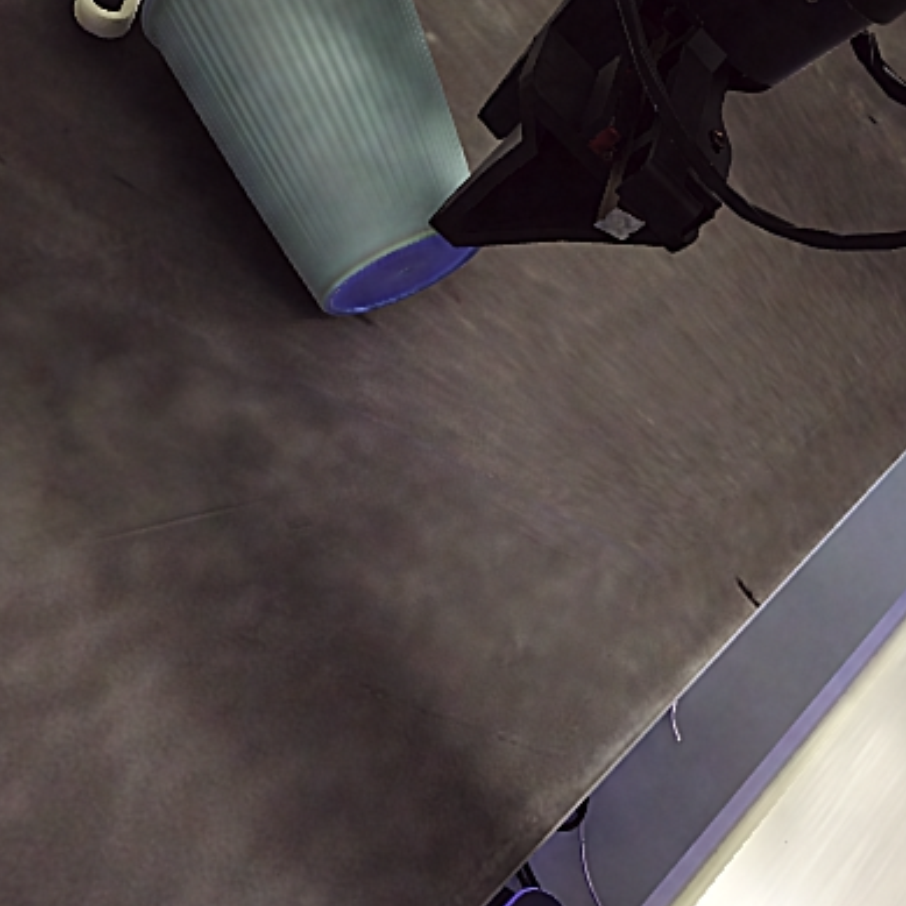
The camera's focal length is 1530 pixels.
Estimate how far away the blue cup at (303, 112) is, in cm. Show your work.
Real size ≈ 7.0 cm
Opposite edges: (214, 141), (435, 70)
Size in the image = √((435 − 214)² + (141 − 70)²) = 232 px
Distance from the camera = focal length × real size / size in the image = 1530 × 7.0 / 232 = 46.2 cm
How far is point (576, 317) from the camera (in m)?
0.55
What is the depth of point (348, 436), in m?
0.46
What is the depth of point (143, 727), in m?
0.37
